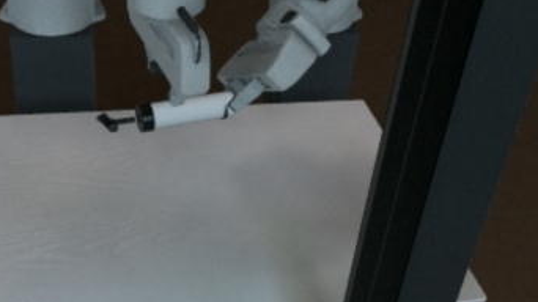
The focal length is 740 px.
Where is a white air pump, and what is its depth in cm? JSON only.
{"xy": [159, 110], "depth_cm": 95.5}
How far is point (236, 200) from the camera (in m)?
1.087
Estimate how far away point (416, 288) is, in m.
0.583
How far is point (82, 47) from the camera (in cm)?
132.0
